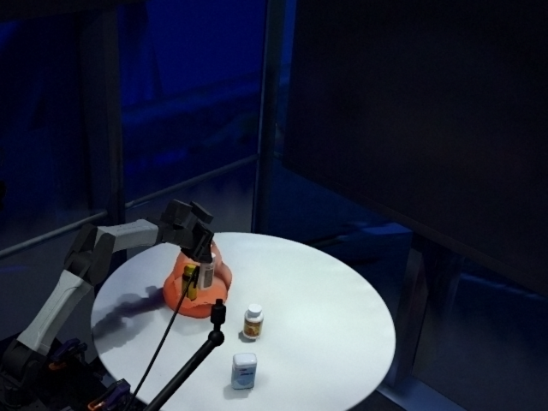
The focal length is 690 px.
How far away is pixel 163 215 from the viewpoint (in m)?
1.916

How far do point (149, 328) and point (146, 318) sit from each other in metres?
0.047

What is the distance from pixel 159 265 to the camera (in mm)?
2244

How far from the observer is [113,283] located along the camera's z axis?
2.137 m

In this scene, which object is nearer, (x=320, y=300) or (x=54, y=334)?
(x=54, y=334)

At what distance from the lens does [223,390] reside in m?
1.798

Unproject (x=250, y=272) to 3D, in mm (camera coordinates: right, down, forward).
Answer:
(-77, 221, 2264)

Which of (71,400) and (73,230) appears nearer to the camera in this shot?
(71,400)

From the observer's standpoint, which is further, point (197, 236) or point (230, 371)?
point (197, 236)

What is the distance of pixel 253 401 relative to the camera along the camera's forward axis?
1.775 metres

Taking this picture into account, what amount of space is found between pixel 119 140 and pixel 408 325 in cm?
151.8

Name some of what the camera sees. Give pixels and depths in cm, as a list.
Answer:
- bottle [255, 330]: 196.3 cm
- white-capped container [244, 379]: 178.3 cm

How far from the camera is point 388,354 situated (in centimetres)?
198.6

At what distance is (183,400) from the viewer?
1.753m

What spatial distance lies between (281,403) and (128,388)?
0.391m

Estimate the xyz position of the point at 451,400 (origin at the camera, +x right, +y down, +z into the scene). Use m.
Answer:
(0.843, 0.925, 3.269)

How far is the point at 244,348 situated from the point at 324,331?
253mm

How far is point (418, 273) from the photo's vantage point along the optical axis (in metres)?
2.969
